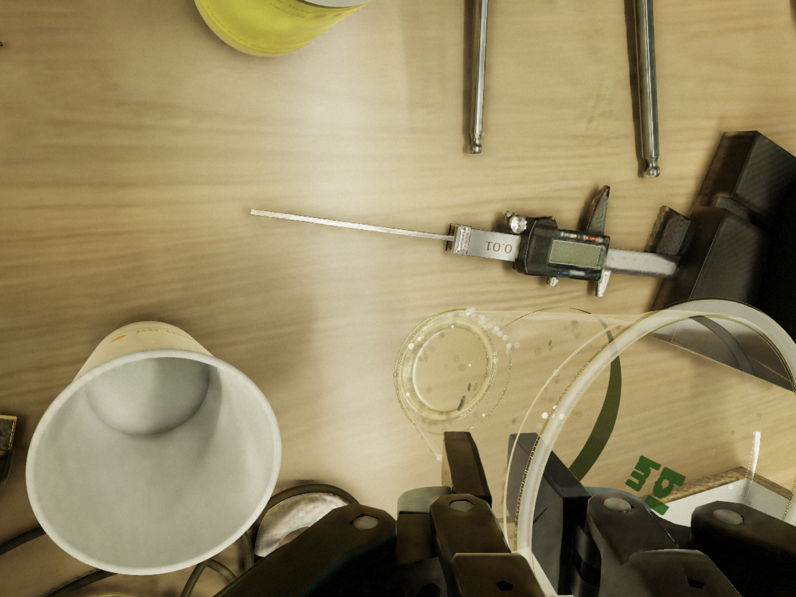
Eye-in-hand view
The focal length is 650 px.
### What's the hand-relative offset to the white cup at (106, 492), in mm?
142 mm to the left, 59 mm down, 104 mm forward.

